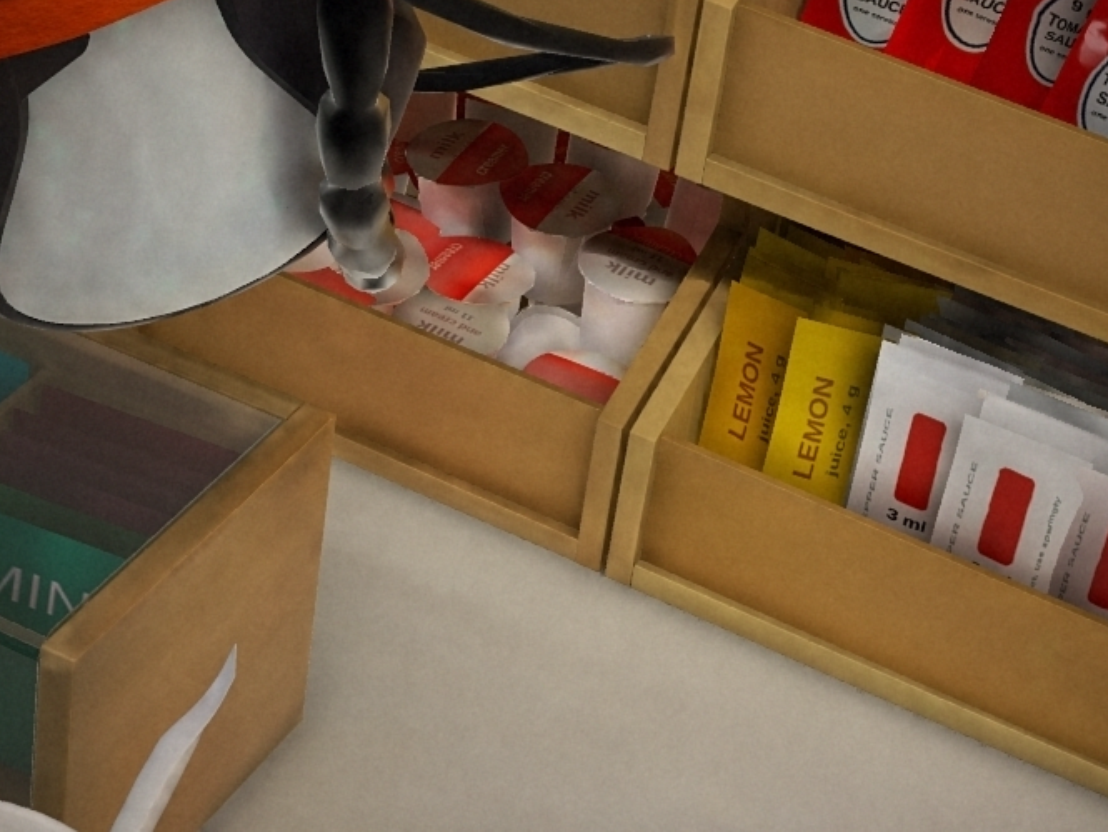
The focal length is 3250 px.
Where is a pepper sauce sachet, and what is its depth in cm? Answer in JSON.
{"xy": [1003, 507], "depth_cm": 82.5}
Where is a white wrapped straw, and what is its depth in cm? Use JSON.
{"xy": [162, 779], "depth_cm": 60.3}
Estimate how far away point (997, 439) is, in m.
0.818
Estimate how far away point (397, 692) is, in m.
0.843
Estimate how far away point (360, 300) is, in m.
0.919
